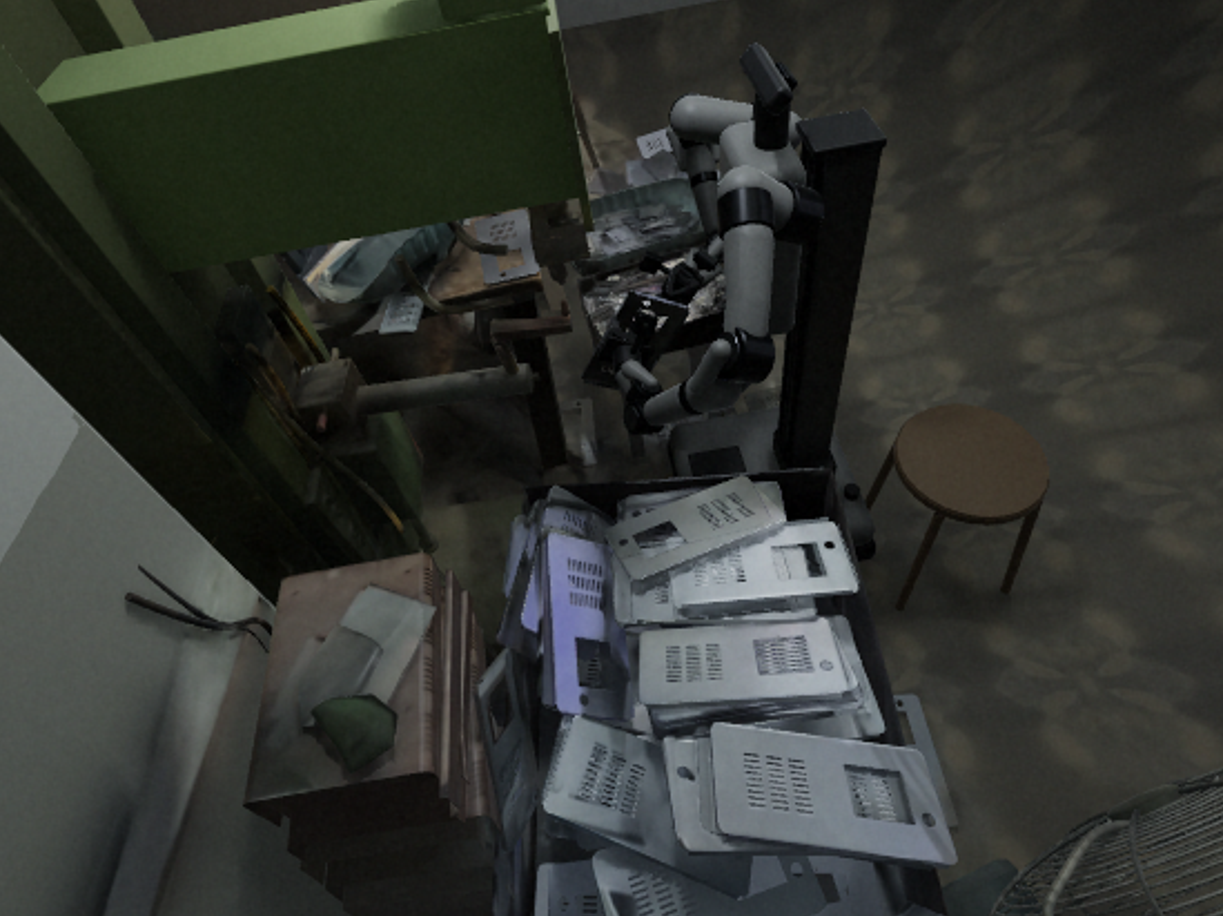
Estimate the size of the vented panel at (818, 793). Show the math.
Actual span ≈ 27.8 cm
Edges: (712, 779), (941, 810)
Apparent span = √((941 - 712)² + (810 - 779)²) = 231 px
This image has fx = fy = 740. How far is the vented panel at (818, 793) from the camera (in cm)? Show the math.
Depth = focal length × actual span / apparent span = 740 × 27.8 / 231 = 89.1 cm
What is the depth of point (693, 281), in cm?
152.9
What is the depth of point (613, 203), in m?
2.073
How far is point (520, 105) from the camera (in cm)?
99.7
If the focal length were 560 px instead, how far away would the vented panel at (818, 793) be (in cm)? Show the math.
Depth = focal length × actual span / apparent span = 560 × 27.8 / 231 = 67.4 cm
